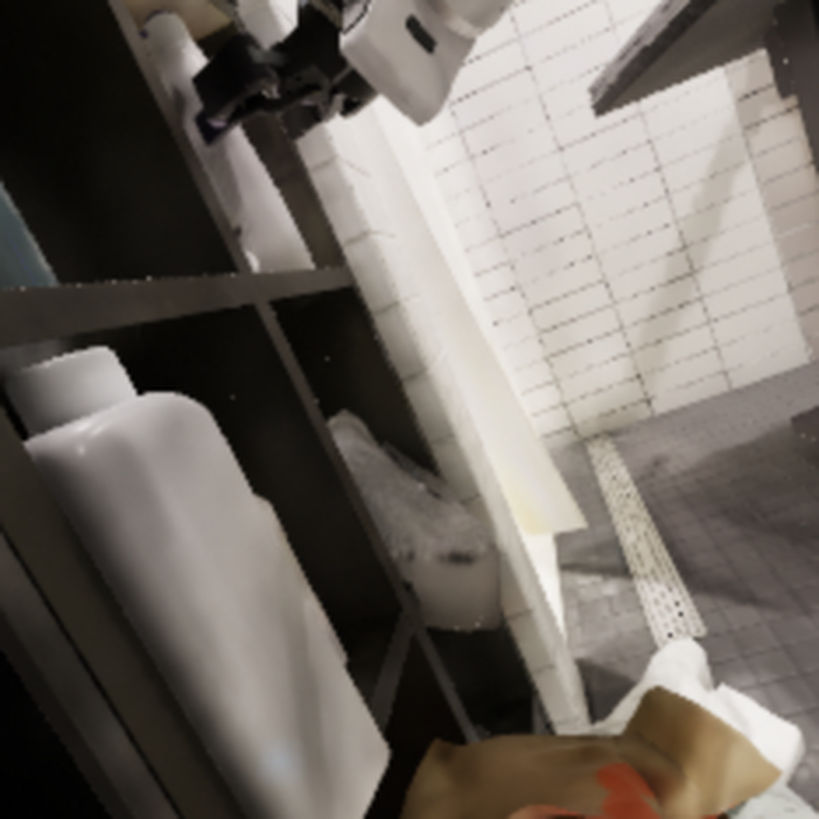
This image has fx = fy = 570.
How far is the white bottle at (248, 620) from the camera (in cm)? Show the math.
Physical span ≈ 5.8 cm
Endpoints: (161, 673), (302, 588)
Apparent span = √((302 - 161)² + (673 - 588)²) = 165 px
Distance from the camera = focal length · physical span / apparent span = 570 · 5.8 / 165 = 20.0 cm
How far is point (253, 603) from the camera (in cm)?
21.5
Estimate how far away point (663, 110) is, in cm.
150.2
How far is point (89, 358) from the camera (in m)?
0.197
